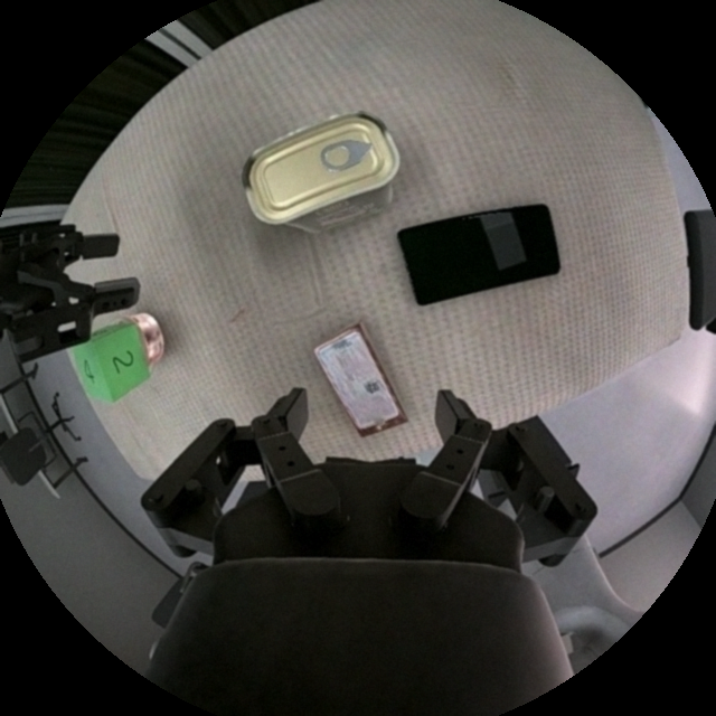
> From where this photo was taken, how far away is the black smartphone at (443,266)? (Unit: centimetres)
~22.2 centimetres.
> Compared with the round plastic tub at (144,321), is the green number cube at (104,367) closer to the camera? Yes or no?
Yes.
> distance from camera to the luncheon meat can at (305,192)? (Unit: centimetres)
~14.1 centimetres.
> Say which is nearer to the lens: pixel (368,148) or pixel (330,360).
Pixel (368,148).
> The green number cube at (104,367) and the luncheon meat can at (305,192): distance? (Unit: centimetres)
~26.2 centimetres.
